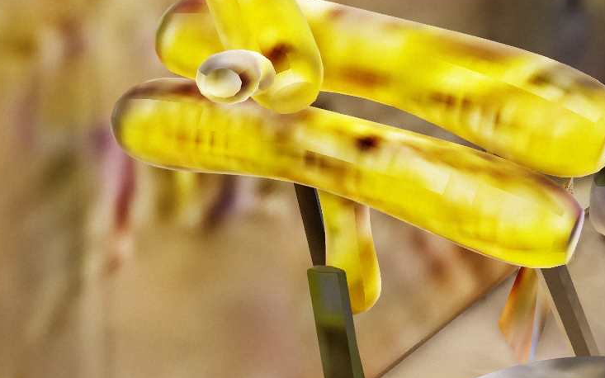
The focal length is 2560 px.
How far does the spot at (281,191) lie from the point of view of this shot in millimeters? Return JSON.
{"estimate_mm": 802}
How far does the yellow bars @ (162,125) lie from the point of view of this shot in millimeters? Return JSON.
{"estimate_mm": 641}
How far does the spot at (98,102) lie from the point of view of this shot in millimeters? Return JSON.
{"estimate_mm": 718}
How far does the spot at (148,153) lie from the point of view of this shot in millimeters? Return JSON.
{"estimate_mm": 643}
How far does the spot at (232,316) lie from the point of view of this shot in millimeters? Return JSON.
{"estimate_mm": 796}
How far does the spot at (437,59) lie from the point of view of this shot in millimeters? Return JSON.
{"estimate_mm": 612}
